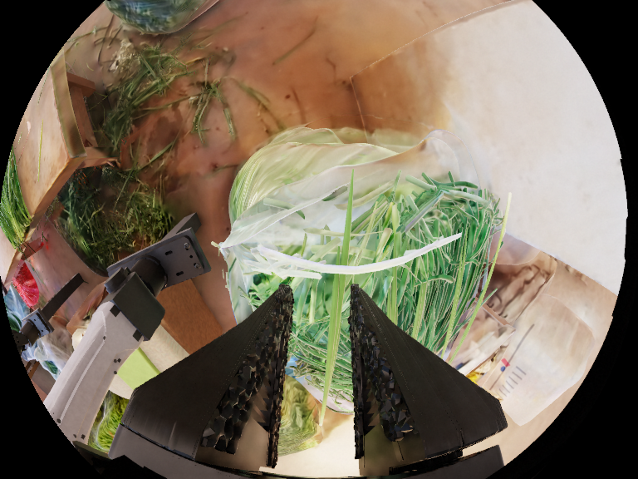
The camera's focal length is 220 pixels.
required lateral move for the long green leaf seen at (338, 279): right
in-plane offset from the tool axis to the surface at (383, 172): right 2.2 in and up 1.1 in
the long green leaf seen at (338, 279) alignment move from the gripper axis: right 0.5 in and down 1.2 in
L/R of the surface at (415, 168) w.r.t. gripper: right
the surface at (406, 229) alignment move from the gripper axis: right 2.1 in and up 0.4 in
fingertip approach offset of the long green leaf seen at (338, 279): 1.9 in
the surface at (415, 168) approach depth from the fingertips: 5.7 in
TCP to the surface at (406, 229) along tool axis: 1.9 in
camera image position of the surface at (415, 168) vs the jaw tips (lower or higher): higher
